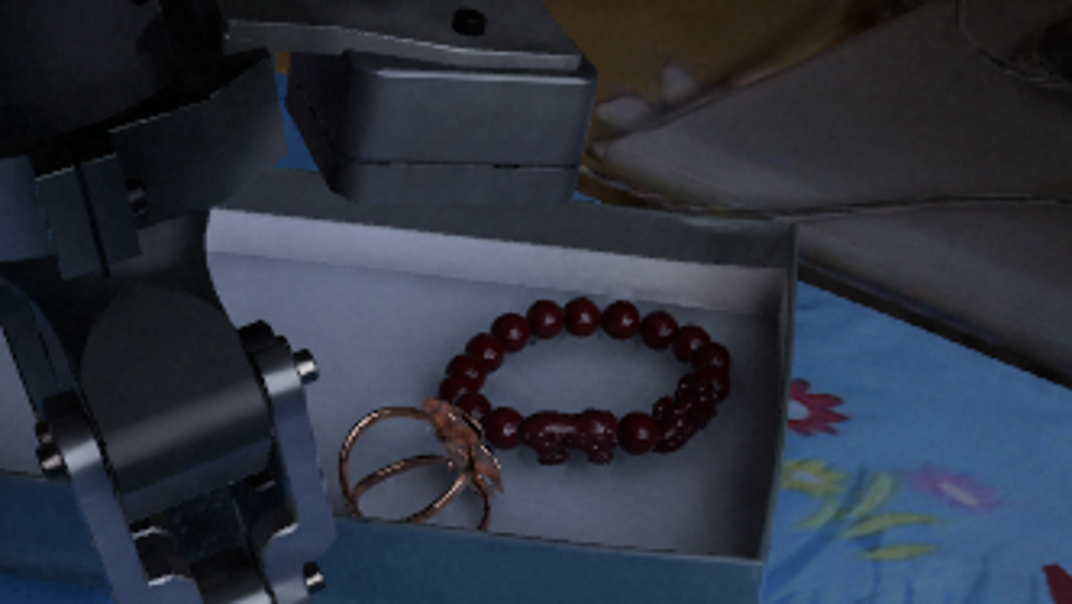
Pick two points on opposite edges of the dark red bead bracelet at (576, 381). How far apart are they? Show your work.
Physical span ≈ 8.4 cm
Edges: (439, 381), (728, 381)
Apparent span = 728 - 439 = 289 px
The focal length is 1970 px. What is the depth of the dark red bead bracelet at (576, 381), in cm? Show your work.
Depth = focal length * physical span / apparent span = 1970 * 8.4 / 289 = 57.3 cm
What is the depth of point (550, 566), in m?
0.47
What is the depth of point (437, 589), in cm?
48.3
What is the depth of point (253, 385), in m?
0.29
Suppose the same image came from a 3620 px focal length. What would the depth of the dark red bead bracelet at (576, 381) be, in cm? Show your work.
Depth = focal length * physical span / apparent span = 3620 * 8.4 / 289 = 105.2 cm
